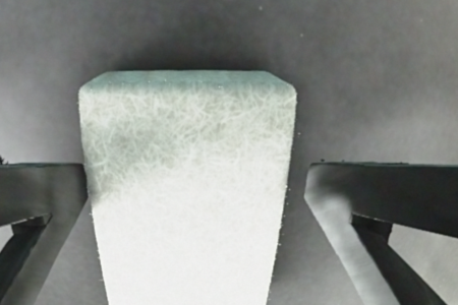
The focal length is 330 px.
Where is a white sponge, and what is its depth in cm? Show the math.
Location: (201, 256)
Endpoints: (91, 209), (282, 209)
Size in pixels = 282 − 91 = 191 px
True size ≈ 5.6 cm
Distance from the camera = focal length × true size / size in pixels = 330 × 5.6 / 191 = 9.7 cm
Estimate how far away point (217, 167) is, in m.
0.088
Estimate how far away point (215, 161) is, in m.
0.088
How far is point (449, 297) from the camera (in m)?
0.159
